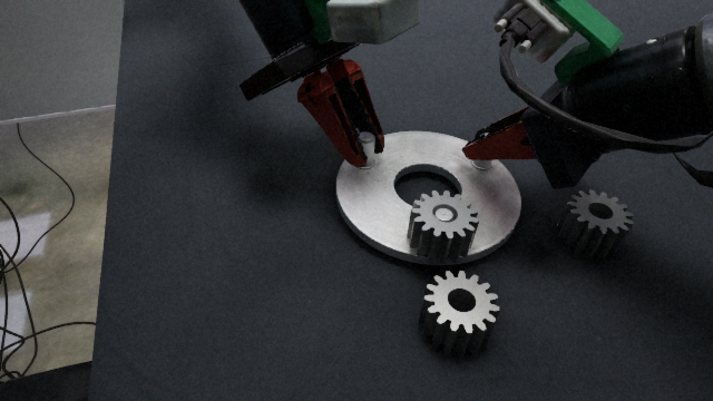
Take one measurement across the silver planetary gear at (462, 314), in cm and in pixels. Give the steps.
Real size ≈ 4.2 cm
Edge pixels: (421, 306), (496, 321)
Apparent size = √((496 − 421)² + (321 − 306)²) = 76 px
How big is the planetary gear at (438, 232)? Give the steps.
Real size ≈ 4.4 cm
Edge pixels: (430, 262), (450, 197)
Apparent size = √((450 − 430)² + (262 − 197)²) = 68 px
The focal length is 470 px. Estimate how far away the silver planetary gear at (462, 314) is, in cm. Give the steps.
Distance = focal length × real size / apparent size = 470 × 4.2 / 76 = 26.0 cm
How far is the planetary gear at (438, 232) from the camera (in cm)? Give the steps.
Distance = focal length × real size / apparent size = 470 × 4.4 / 68 = 30.4 cm
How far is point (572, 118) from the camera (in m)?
0.199
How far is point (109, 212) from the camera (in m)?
0.343
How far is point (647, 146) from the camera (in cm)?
19.2
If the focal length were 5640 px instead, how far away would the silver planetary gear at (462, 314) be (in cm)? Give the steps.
Distance = focal length × real size / apparent size = 5640 × 4.2 / 76 = 311.7 cm
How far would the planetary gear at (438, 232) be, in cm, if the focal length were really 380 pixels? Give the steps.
Distance = focal length × real size / apparent size = 380 × 4.4 / 68 = 24.6 cm
